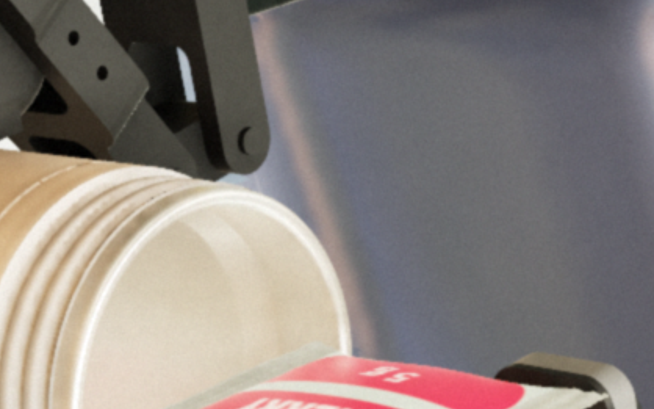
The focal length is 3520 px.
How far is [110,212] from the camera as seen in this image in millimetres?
533

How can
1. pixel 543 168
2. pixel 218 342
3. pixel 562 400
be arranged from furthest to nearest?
pixel 543 168 → pixel 218 342 → pixel 562 400

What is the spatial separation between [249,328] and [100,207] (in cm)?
4.6

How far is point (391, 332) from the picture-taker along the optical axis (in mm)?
1153

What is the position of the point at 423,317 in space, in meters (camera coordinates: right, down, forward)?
(0.031, 0.036, 1.138)

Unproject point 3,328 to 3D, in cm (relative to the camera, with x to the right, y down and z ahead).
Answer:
(-4.9, 1.9, 53.1)

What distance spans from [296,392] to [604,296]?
561mm

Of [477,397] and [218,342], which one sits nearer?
[477,397]

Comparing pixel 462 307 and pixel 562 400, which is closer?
pixel 562 400

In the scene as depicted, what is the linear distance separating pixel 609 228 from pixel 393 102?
81 millimetres

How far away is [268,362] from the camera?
1.786 ft

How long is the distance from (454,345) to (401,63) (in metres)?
0.108

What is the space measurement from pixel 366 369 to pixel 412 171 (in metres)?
0.575

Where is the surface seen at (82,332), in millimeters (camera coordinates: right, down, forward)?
(-36, 19, 519)

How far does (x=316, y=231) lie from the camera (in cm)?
114.4

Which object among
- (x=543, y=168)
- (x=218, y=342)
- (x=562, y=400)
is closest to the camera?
(x=562, y=400)

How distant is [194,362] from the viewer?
22.88 inches

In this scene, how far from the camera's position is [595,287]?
1076 millimetres

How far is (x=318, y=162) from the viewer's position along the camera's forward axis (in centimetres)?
112.8

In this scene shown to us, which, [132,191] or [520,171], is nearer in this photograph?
[132,191]

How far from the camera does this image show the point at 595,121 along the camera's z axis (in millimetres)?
1035

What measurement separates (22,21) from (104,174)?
34 mm

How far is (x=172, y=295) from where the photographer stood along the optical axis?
0.581 m
